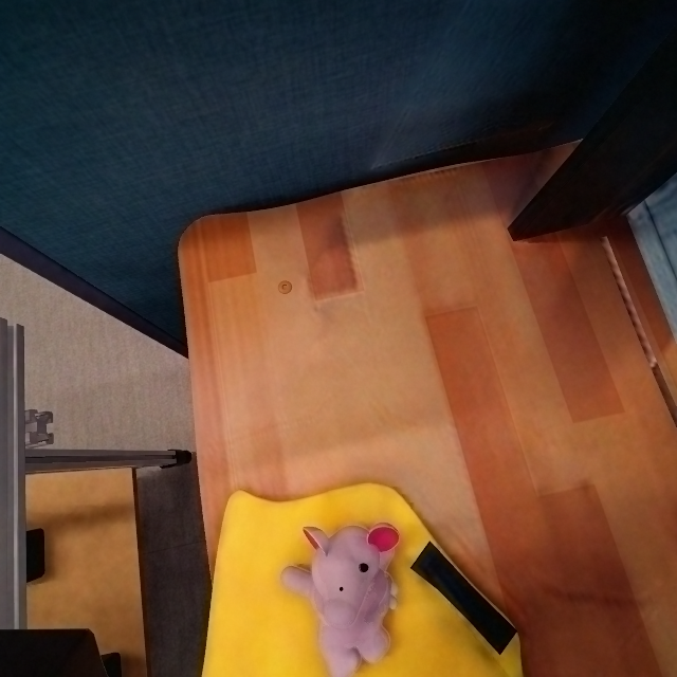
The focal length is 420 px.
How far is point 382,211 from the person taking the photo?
0.263 meters

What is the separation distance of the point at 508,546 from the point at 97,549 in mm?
557

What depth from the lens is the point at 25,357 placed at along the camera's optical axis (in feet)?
2.671

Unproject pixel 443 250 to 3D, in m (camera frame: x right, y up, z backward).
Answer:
(0.063, 0.053, -0.254)

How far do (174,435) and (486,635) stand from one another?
677mm

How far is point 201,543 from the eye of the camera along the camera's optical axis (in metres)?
0.715

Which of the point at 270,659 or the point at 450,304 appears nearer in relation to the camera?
the point at 270,659

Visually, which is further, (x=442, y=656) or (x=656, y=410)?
(x=656, y=410)

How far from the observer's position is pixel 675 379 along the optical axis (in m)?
0.229

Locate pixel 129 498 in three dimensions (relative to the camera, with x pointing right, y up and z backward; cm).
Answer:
(-28.2, -21.6, -57.1)

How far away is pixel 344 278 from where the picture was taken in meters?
0.252

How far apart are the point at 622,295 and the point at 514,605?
0.578 ft

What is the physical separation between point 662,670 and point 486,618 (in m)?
0.084

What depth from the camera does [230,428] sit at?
23.1cm

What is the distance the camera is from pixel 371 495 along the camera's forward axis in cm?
21.6

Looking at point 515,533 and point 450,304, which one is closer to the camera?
point 515,533

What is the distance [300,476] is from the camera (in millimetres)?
223
